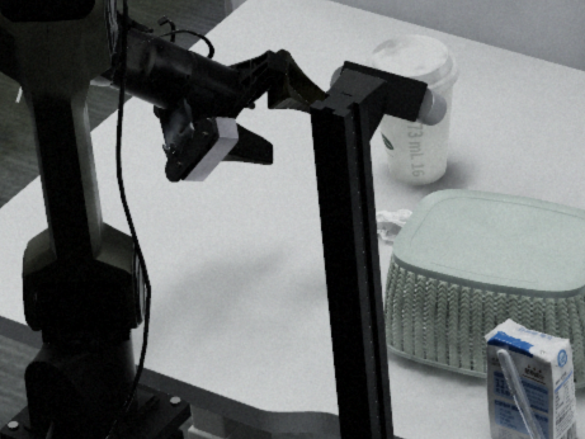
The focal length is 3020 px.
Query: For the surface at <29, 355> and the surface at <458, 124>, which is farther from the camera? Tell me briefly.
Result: The surface at <29, 355>.
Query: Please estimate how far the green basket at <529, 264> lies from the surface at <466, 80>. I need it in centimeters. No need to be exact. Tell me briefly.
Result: Best guess: 47 centimetres.
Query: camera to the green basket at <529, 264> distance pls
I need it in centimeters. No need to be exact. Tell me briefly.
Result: Looks like 260 centimetres.
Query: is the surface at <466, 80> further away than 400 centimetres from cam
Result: no
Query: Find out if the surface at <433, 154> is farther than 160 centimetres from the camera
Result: yes
